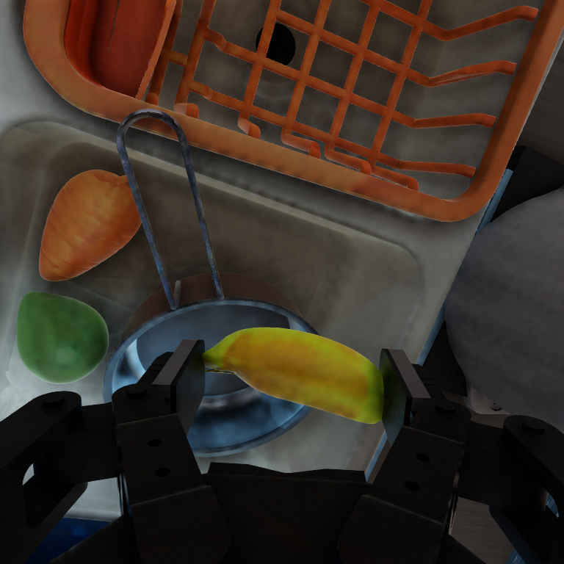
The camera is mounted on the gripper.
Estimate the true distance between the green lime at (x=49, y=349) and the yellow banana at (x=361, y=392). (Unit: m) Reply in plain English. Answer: A straight line from the green lime at (x=49, y=349) to the yellow banana at (x=361, y=392) would be 0.12m long.
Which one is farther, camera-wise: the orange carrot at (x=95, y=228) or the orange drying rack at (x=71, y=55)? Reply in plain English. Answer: From the camera's viewpoint, the farther of the orange carrot at (x=95, y=228) and the orange drying rack at (x=71, y=55) is the orange carrot.
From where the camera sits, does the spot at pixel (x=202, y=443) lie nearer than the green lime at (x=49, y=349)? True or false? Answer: false
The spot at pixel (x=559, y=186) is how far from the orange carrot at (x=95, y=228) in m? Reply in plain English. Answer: Measured in 3D, the distance from the orange carrot at (x=95, y=228) to the spot at pixel (x=559, y=186) is 0.28m.
